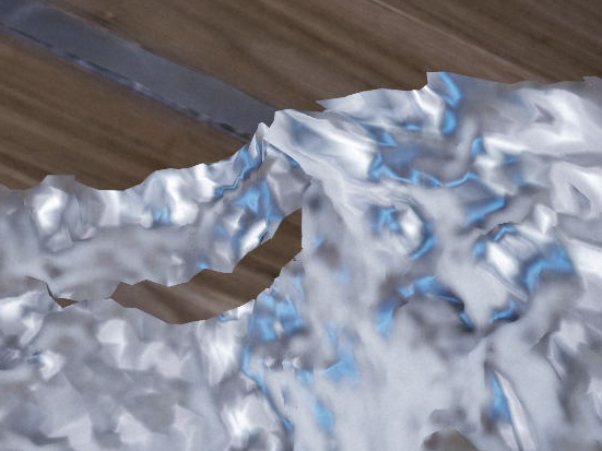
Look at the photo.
depth from camera for the spot at (333, 369)
Reply in plain English.
About 215 mm.
Which object has the greater depth, the spot at (305, 97) or the spot at (184, 426)? Reply in plain English.
The more distant is the spot at (305, 97).
Which one is closer to the lens, the spot at (477, 99) or the spot at (82, 140), in this image? Reply in plain English.
The spot at (477, 99) is the nearer one.
does the spot at (299, 391) exceed 290 mm in distance from the camera
True or false?
false
Calculate the distance from the spot at (299, 391) to the spot at (305, 97). Reply in plain English.
That's roughly 200 mm.
